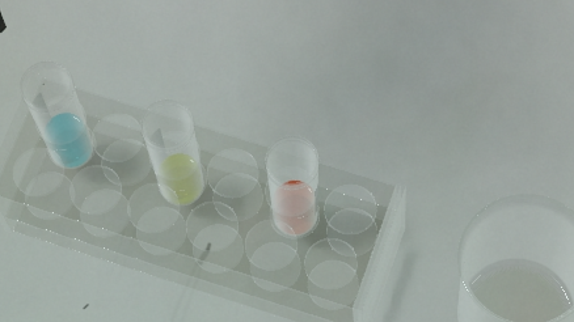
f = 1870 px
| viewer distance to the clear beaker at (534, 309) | 1.14 m. |
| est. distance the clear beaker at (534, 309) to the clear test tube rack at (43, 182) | 0.31 m. |
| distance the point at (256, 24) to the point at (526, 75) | 0.18 m. |
